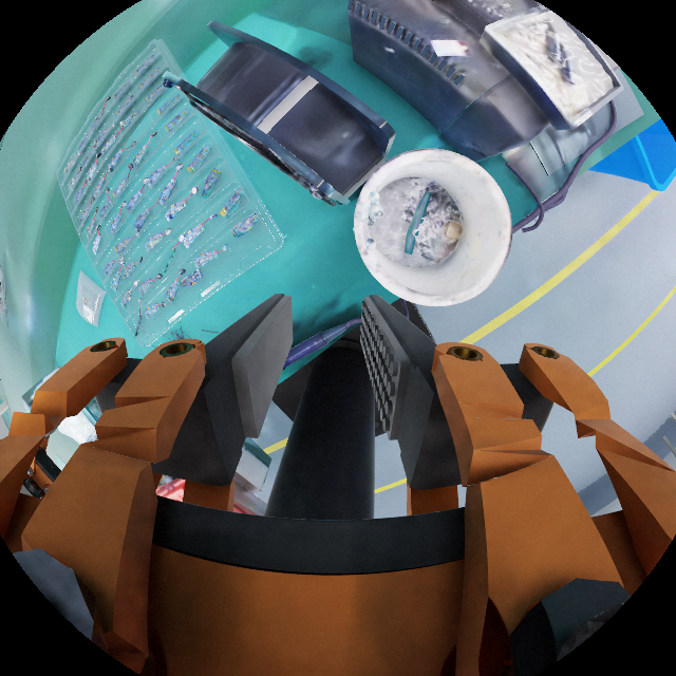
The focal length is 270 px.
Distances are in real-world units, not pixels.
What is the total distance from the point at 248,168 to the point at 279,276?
10.0cm

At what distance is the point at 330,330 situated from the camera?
0.236 meters

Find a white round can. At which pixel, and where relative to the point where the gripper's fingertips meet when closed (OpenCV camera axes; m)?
[456,170], offset (0.070, -0.085, 0.008)

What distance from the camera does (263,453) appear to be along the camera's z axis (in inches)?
33.54

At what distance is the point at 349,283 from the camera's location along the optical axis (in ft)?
0.740

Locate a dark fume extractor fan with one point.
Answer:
(327,145)

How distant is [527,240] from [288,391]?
3.361 ft

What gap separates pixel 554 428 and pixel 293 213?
1.834 m

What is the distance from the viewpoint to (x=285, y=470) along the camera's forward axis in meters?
0.344

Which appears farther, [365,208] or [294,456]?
[294,456]

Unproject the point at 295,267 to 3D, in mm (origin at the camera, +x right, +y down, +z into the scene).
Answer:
(-37, -60, 224)

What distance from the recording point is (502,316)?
97.1 cm

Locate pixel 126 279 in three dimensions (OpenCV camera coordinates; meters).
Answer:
(-0.243, -0.067, 0.238)

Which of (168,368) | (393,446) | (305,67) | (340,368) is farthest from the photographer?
(393,446)

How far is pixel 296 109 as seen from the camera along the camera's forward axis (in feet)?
0.255

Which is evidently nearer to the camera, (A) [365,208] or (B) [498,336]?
(A) [365,208]

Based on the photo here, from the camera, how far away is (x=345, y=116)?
0.277 feet

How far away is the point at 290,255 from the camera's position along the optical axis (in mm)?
219

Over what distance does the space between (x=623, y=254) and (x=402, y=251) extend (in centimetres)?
148.7
